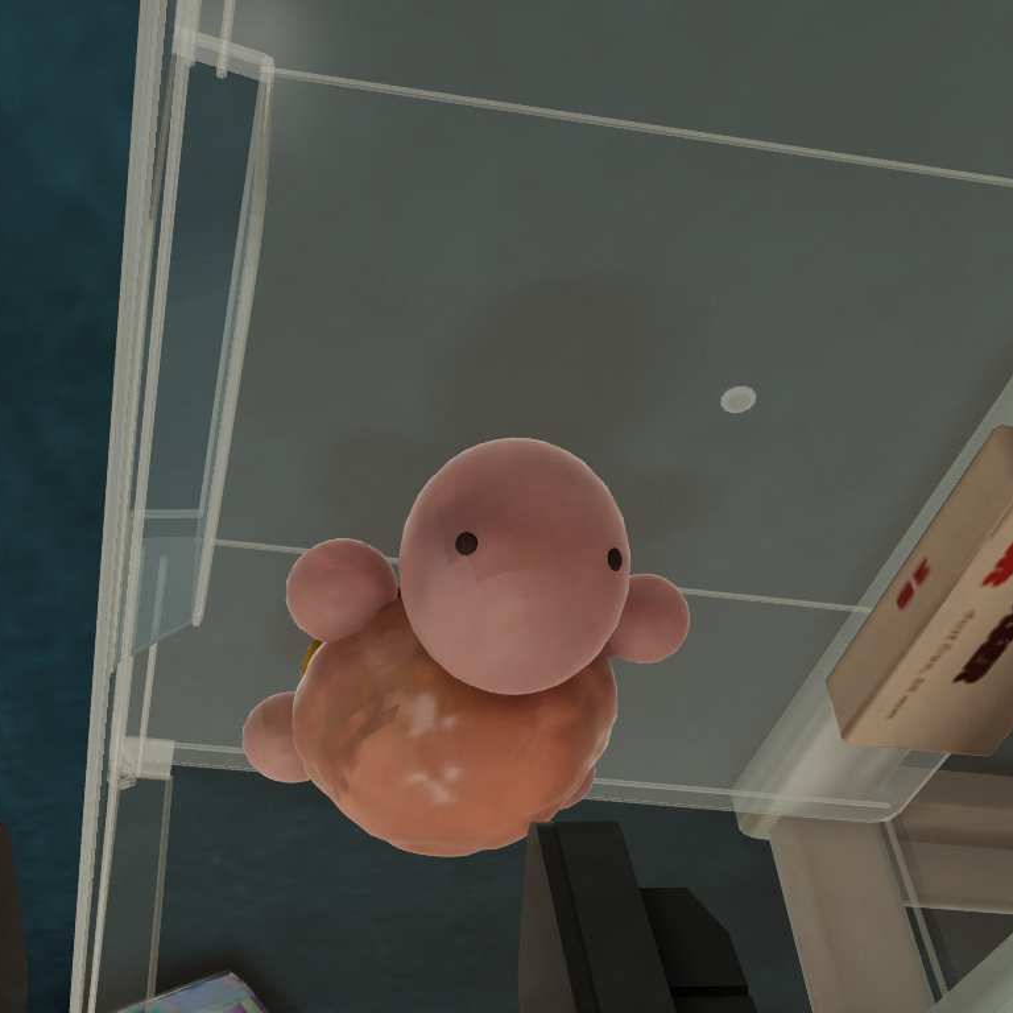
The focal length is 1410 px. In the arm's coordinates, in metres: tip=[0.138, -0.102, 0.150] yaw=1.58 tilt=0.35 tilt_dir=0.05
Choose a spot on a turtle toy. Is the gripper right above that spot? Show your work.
Turtle toy: pixel (387, 710)
Spot straight below the gripper: (284, 310)
Offset right in the image ≈ 0.013 m
Offset up in the image ≈ -0.052 m
Image right, in the arm's axes = (cos(yaw), sin(yaw)) = (cos(1.58), sin(1.58)) = (-0.009, 1.000)
Image up, in the arm's axes = (-sin(yaw), cos(yaw)) = (-1.000, -0.009)
Move = offset right × image right + offset up × image up = 0.013 × (-0.009, 1.000) + (-0.052) × (-1.000, -0.009) = (0.052, 0.013) m
Goal = tip + move = (0.138, -0.102) + (0.052, 0.013) = (0.190, -0.089) m
Length of the move = √(0.052² + 0.013²) = 0.054 m
Lined up (within 0.02 m)? 0.054 ≥ 0.02, so no
